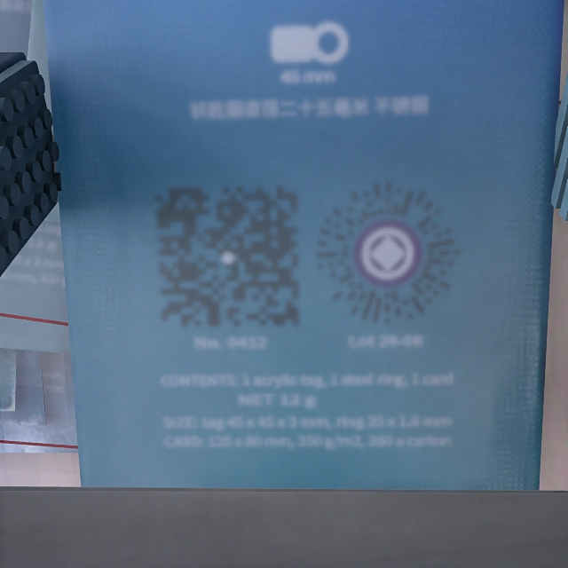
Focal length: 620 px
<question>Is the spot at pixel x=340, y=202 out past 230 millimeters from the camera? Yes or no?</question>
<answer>no</answer>
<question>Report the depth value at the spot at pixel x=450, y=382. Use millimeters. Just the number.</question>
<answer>105</answer>
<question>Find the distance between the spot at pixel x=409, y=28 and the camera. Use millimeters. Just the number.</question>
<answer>96</answer>
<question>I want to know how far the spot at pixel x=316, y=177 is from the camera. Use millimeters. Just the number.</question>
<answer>100</answer>
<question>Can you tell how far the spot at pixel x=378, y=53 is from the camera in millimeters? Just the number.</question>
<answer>97</answer>
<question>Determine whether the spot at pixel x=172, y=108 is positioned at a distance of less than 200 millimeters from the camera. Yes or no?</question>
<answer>yes</answer>
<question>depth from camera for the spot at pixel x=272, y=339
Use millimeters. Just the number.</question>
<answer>105</answer>
